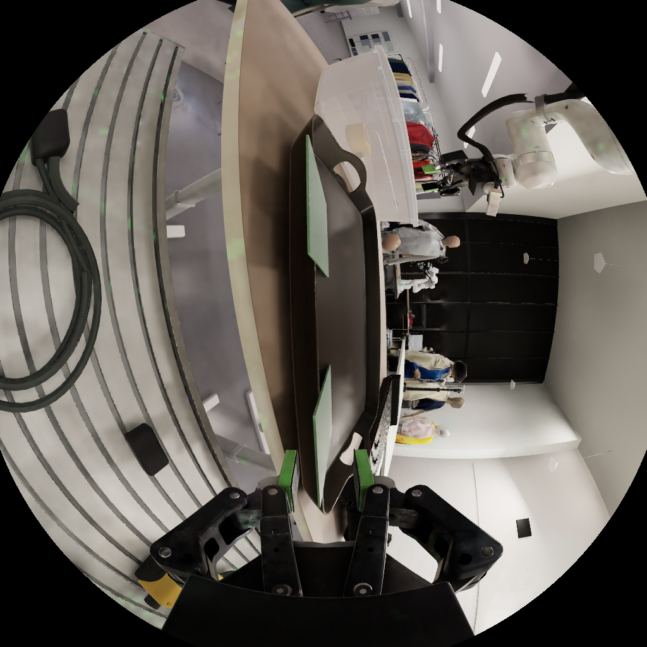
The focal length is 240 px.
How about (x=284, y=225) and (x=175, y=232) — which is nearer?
(x=284, y=225)

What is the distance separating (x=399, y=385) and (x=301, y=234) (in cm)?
62.5

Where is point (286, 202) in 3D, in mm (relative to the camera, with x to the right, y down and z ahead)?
(-30, -99, 176)

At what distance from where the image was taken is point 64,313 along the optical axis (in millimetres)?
106

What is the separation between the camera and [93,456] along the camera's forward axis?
11.3 cm

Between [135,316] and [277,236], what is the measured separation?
0.498 ft

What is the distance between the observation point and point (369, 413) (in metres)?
0.416

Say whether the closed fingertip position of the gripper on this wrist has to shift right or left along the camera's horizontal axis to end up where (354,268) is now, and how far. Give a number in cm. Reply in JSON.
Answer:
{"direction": "right", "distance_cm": 4.4}

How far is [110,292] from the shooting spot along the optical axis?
151 millimetres

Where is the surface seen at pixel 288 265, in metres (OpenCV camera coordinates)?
(-0.028, -0.046, 0.184)

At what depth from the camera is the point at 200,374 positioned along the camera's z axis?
3.559 feet

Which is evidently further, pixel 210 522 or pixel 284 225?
pixel 284 225

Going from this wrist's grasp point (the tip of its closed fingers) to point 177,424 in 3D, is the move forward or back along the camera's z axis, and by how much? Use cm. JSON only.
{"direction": "forward", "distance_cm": 7.5}

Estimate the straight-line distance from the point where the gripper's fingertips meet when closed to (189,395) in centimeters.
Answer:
18.4

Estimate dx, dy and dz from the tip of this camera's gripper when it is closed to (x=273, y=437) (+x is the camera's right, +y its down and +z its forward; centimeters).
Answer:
(-4.2, 0.0, 3.5)

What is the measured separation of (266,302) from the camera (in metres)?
0.158

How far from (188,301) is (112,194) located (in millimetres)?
996

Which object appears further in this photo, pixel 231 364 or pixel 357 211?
pixel 231 364

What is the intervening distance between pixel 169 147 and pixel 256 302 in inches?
49.42

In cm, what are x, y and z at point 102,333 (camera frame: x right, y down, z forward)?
(-18.7, 0.8, 14.1)

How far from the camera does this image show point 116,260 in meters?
0.151

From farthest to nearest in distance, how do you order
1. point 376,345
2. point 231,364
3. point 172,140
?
point 231,364, point 172,140, point 376,345

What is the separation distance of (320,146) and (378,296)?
0.891 ft

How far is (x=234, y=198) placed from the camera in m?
0.130

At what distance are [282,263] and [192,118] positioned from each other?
1.433 meters

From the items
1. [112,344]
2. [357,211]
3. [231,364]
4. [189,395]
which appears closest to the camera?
[112,344]

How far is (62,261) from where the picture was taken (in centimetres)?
10.1
